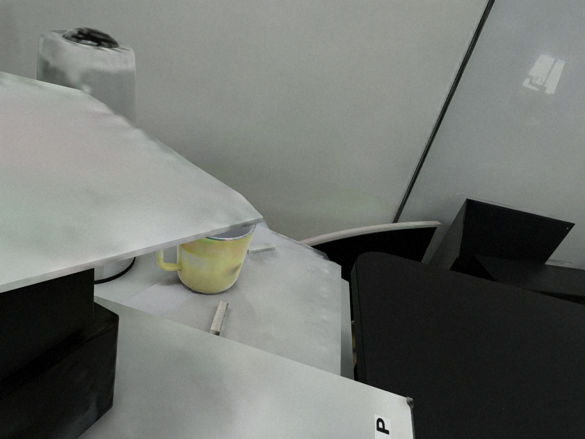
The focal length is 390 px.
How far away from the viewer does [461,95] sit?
1228 mm

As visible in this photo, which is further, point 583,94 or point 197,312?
point 583,94

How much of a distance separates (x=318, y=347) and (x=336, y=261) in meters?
0.69

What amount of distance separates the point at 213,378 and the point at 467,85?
123.3 cm

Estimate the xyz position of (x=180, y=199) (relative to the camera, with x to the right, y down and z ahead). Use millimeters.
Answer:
(-53, -10, 186)

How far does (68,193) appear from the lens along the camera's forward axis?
0.17 meters

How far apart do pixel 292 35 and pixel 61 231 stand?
1092 mm

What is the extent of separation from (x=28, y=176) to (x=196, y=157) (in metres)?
1.12

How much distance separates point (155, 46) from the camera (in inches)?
42.60

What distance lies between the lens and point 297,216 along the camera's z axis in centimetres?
141.1

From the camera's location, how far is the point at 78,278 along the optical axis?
0.17 meters

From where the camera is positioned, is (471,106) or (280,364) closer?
(280,364)

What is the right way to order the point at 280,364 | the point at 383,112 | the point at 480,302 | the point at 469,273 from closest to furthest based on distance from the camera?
1. the point at 280,364
2. the point at 480,302
3. the point at 383,112
4. the point at 469,273

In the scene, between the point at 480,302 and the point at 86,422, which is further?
the point at 480,302

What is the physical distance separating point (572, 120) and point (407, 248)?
700mm

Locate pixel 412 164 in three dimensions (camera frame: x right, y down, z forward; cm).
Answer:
(41.2, -18.9, 134.4)

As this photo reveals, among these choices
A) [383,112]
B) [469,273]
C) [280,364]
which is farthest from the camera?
[469,273]

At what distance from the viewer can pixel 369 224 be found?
145.7 centimetres

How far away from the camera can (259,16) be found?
1067 mm

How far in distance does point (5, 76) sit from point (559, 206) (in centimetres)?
172.1

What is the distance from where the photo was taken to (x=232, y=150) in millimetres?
1258

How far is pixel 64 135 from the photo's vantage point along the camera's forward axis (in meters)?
0.21

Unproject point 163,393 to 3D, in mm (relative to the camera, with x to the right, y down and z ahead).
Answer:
(-82, 111, 250)
